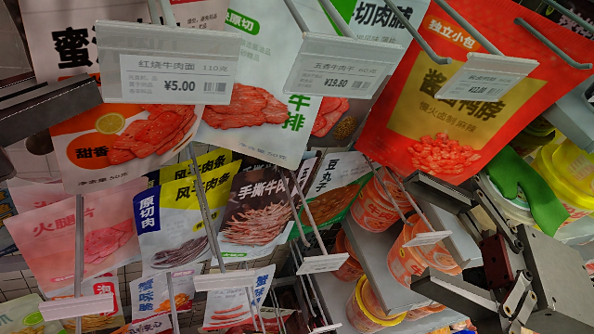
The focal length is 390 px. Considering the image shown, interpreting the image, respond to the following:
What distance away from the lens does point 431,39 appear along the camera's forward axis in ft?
1.643

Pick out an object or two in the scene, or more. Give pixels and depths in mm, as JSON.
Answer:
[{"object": "green curved sheet", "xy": [543, 198], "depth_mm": 576}]

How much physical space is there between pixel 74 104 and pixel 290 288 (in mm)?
1252

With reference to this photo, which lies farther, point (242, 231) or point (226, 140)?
point (242, 231)

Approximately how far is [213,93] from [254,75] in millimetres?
197

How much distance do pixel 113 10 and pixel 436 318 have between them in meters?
1.138

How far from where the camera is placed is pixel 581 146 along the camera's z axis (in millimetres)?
445

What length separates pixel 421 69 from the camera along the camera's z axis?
0.520m

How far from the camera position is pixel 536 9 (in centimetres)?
68.3

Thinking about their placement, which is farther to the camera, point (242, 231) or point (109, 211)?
point (242, 231)

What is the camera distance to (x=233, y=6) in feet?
1.157

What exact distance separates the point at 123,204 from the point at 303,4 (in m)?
0.378

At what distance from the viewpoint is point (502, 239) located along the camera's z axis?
0.347 meters

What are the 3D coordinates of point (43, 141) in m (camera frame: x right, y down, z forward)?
(-0.260, -0.026, 0.399)

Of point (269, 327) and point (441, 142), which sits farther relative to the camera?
point (269, 327)

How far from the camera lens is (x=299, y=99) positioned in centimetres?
40.7

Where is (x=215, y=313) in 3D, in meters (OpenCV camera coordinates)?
(-0.187, 0.336, 0.897)

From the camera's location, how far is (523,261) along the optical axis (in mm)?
345
